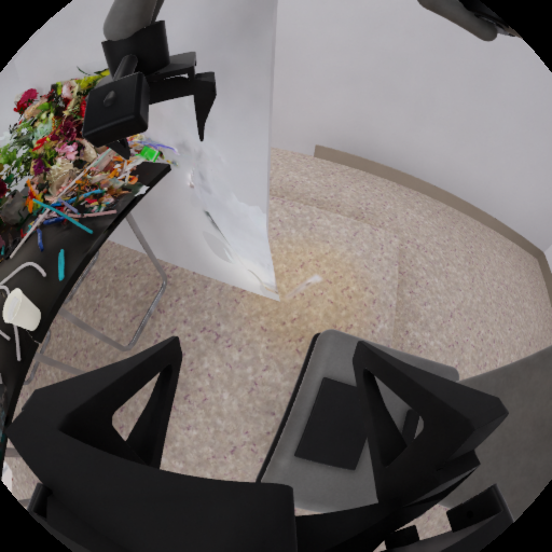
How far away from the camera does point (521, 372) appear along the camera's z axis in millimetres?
122

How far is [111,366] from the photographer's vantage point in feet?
0.20

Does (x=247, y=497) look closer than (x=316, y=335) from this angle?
Yes

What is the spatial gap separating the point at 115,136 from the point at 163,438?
170mm

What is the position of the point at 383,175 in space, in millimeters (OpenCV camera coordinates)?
(668, -628, 1275)

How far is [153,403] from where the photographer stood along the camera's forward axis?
8.3cm

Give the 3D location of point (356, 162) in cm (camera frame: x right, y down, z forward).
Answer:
(49.3, -69.8, 127.7)

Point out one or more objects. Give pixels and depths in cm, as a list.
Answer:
- white cup (13, 312): 20.4 cm

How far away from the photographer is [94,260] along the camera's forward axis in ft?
2.83

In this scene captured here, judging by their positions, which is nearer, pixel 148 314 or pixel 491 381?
pixel 491 381

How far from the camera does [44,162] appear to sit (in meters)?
0.31

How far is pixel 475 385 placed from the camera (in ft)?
0.59

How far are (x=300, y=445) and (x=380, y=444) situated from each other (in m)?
0.45

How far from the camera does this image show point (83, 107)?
0.910 feet

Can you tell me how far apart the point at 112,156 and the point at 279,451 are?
27.81 inches

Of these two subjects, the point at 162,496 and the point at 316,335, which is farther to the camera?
the point at 316,335

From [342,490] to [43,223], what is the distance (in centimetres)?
89.9

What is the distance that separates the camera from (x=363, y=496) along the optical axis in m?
0.35
